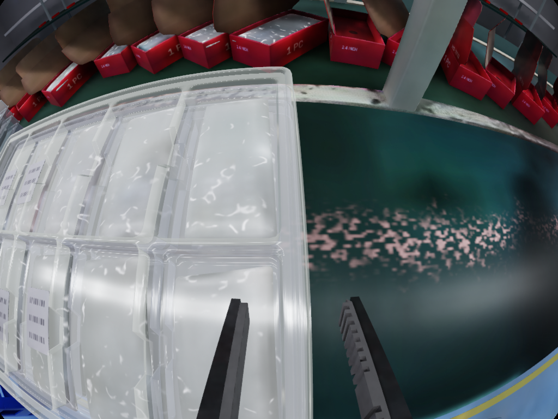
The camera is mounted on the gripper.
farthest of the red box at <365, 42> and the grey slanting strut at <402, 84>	the red box
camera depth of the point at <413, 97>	220 millimeters
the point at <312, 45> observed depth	288 millimeters
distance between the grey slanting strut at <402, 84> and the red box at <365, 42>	93 millimeters
